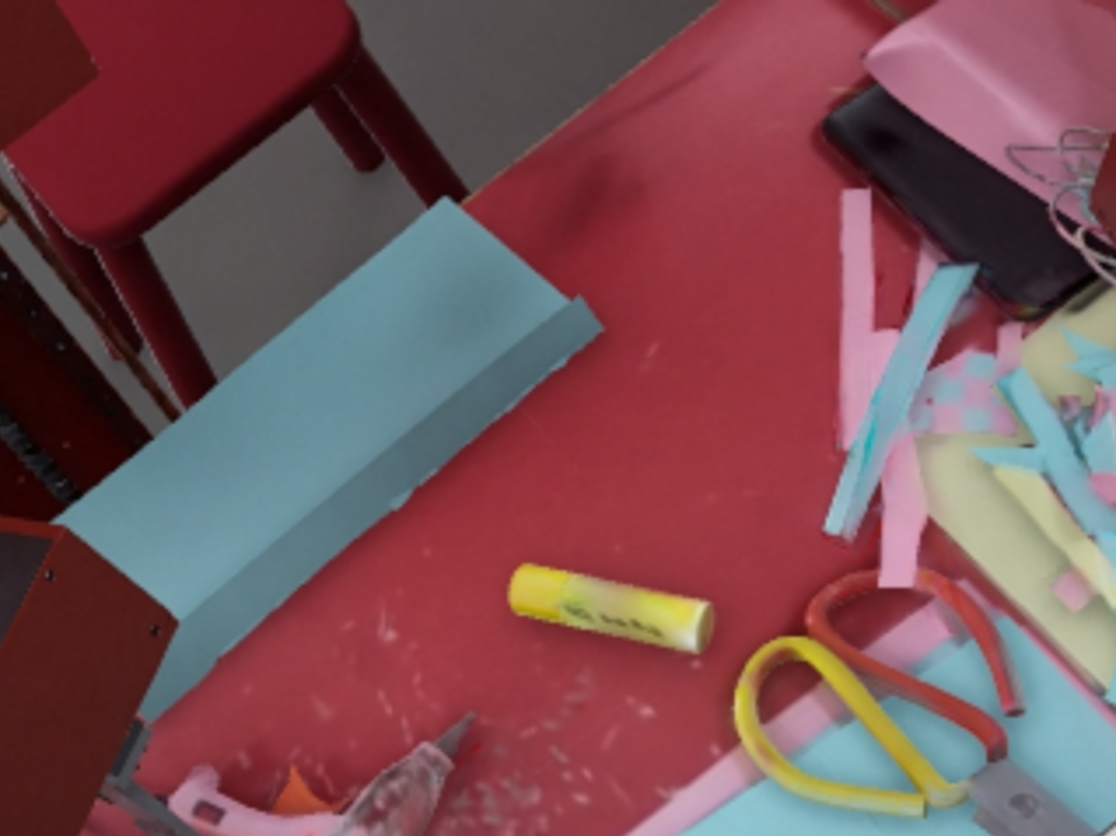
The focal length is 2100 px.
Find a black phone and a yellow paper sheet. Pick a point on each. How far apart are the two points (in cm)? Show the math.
Black phone: at (984, 229), depth ≈ 99.9 cm
Yellow paper sheet: at (1023, 554), depth ≈ 92.3 cm
Gap in the image plane ≈ 15.3 cm
Depth gap = 99.9 − 92.3 = 7.6 cm
Straight-line distance = √(gap in the image plane² + depth gap²) = √(15.3² + 7.6²) = 17.1 cm
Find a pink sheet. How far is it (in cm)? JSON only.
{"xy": [687, 813], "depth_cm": 92.2}
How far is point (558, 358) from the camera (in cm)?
105.7
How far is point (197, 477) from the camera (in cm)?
110.9
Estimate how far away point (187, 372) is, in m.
1.77
